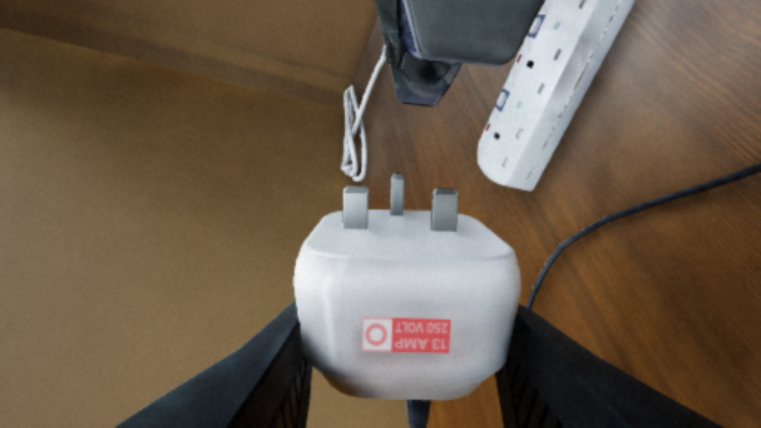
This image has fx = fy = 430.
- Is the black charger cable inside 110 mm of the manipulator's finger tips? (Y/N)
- N
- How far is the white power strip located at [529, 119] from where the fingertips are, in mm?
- It's 216 mm.
